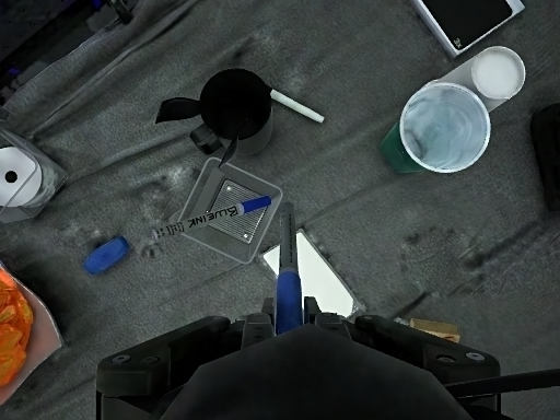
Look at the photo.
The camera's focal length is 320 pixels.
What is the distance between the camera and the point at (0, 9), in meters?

0.449

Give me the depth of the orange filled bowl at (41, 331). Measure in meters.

0.443

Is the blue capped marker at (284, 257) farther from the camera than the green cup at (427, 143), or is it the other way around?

green cup

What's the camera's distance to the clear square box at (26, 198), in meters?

0.401

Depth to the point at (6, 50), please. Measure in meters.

0.448

